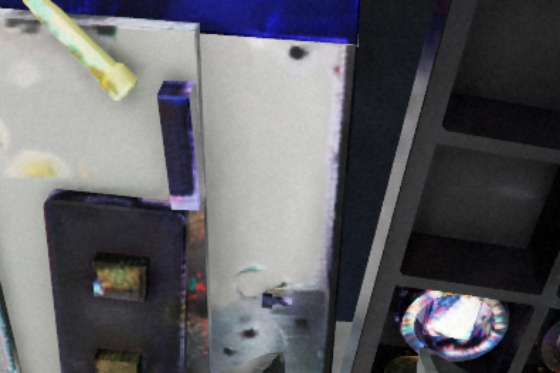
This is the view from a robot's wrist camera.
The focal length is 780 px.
**Question:** Exceeds 3.9 cm in width: the dark purple bar? Answer yes or no.
**Answer:** no

**Question:** Tell me which of the dark purple bar and the dark rectangular plate located at (111, 352) is more distant from the lens.
**Answer:** the dark rectangular plate

